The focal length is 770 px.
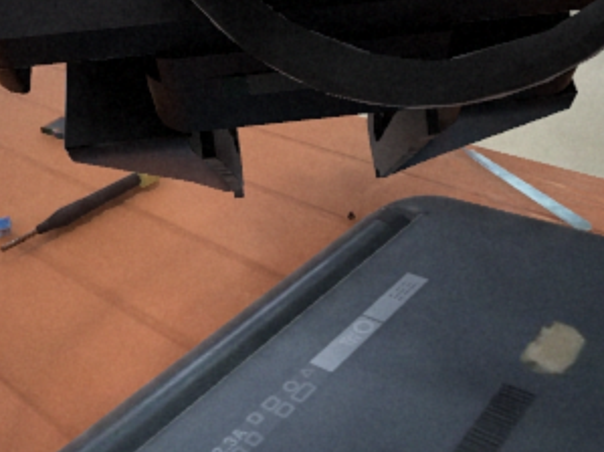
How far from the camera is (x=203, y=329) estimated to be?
12.60 inches

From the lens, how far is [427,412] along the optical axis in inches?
9.17

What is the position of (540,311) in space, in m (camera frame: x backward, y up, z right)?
(-0.271, -0.030, 0.084)

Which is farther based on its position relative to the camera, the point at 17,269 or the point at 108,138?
the point at 17,269

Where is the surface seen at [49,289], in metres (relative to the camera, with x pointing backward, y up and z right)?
(-0.357, -0.029, -0.116)

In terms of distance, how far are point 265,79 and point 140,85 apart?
28 mm

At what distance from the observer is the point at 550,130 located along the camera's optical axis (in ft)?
5.102

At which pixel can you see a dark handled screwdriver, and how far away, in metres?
(95,202), 0.416 metres

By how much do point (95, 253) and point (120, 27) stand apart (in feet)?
0.956

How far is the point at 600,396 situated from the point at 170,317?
17.5 cm

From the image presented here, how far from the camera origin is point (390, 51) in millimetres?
114

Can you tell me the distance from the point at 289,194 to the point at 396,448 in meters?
0.218

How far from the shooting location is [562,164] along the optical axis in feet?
4.645

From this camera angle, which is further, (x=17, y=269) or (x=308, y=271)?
(x=17, y=269)

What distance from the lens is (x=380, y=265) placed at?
0.306 meters

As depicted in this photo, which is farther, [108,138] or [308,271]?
[308,271]

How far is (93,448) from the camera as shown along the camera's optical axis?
0.235 metres

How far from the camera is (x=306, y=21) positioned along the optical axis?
4.25 inches
